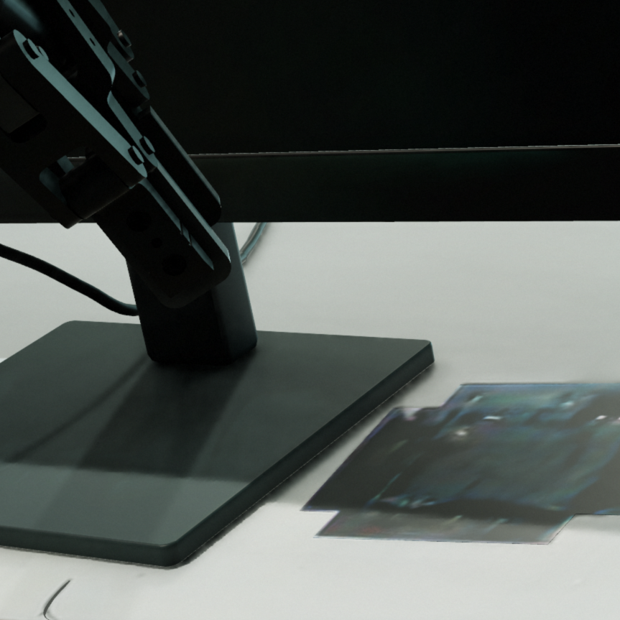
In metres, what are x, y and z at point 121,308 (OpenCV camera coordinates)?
(-0.092, -0.001, 1.172)

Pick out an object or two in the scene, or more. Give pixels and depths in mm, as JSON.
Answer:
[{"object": "monitor cable", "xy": [22, 256], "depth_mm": 1141}]

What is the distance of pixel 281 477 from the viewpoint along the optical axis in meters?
1.034

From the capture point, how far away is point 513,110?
2.714 feet

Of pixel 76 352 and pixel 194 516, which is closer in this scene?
pixel 194 516

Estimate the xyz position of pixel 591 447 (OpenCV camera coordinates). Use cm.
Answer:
(11.8, 5.8, 101.0)

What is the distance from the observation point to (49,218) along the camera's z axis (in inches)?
37.32

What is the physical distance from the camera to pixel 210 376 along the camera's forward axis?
3.751 feet

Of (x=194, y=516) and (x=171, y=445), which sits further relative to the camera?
(x=171, y=445)

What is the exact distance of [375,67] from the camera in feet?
2.806

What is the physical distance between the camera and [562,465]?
998 millimetres

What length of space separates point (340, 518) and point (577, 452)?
10.4 centimetres

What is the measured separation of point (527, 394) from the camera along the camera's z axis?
1077 millimetres

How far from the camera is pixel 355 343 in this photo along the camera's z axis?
1147mm

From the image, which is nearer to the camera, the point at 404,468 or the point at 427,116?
the point at 427,116

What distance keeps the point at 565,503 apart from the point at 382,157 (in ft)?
0.612

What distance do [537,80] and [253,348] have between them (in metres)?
0.376

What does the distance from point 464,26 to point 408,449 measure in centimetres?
26.5
